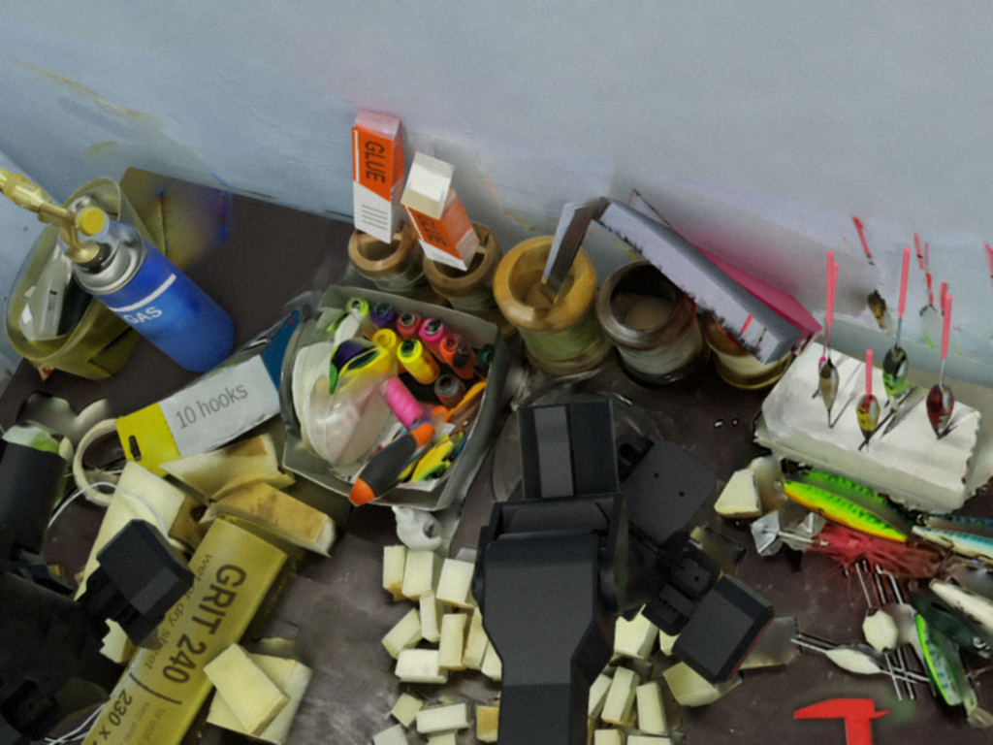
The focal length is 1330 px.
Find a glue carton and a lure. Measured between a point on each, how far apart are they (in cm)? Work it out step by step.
Glue carton: at (428, 176), depth: about 100.2 cm
Lure: at (799, 523), depth: about 101.2 cm
Offset in the image plane: about 38.6 cm
Depth offset = 101.2 - 100.2 = 1.0 cm
Distance = sqrt(offset in the image plane^2 + depth offset^2) = sqrt(38.6^2 + 1.0^2) = 38.6 cm
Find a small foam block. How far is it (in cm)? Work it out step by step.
Position in the image: (424, 660)
Opposite edges: (397, 662), (441, 666)
Size in pixels = sqrt((441 - 397)^2 + (666 - 662)^2) = 44 px
Actual size: about 3.6 cm
Depth = focal length * actual size / size in pixels = 1330 * 3.6 / 44 = 108.8 cm
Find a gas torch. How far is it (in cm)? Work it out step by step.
Position in the image: (114, 275)
Opposite edges: (86, 290), (140, 232)
Size in pixels = sqrt((140 - 86)^2 + (290 - 232)^2) = 79 px
Actual size: about 6.5 cm
Depth = focal length * actual size / size in pixels = 1330 * 6.5 / 79 = 109.4 cm
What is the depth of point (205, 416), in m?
1.181
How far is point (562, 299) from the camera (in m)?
1.085
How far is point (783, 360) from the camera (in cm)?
105.7
